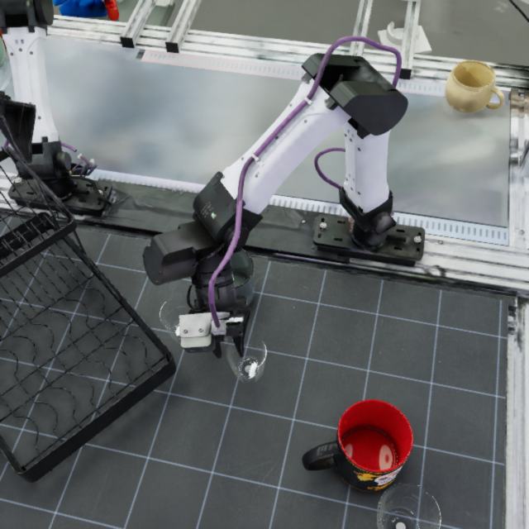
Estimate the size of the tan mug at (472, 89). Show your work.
Actual size ≈ 11.1 cm
Edge pixels: (468, 60), (476, 111)
Apparent size = sqrt((476 - 468)^2 + (111 - 60)^2) = 52 px
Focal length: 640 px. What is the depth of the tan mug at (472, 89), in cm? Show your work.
Depth = focal length * actual size / apparent size = 640 * 11.1 / 52 = 136.6 cm
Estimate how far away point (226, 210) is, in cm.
83.6
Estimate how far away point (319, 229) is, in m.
1.185
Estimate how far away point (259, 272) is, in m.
1.174
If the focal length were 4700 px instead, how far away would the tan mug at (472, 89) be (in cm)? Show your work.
Depth = focal length * actual size / apparent size = 4700 * 11.1 / 52 = 1003.3 cm
